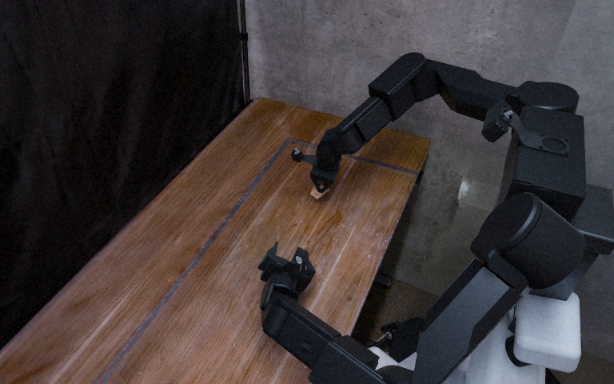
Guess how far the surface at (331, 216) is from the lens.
about 1.36 m
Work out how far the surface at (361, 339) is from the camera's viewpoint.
about 2.00 m
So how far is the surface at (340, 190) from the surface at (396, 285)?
about 0.96 m
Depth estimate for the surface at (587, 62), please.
about 1.27 m
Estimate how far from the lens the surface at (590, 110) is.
about 1.34 m
